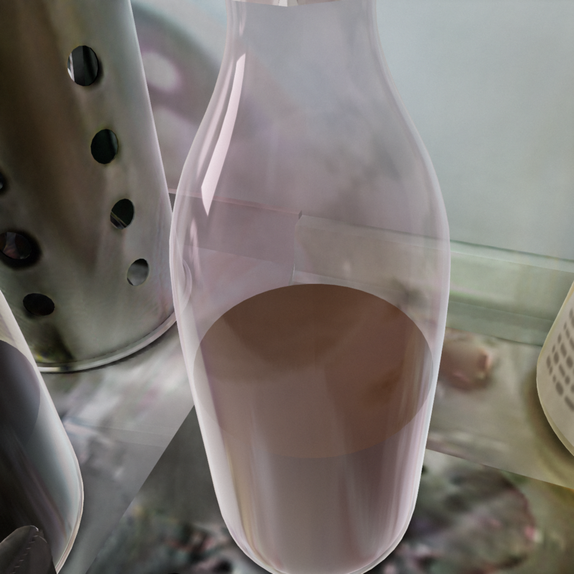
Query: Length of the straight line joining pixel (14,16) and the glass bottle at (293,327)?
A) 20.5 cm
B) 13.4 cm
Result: B
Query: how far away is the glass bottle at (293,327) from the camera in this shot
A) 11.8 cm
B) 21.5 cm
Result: A
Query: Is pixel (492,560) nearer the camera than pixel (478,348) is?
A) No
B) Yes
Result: B
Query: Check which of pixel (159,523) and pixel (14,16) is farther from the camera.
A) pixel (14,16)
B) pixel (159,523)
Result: B
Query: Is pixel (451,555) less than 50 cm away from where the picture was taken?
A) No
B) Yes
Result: B
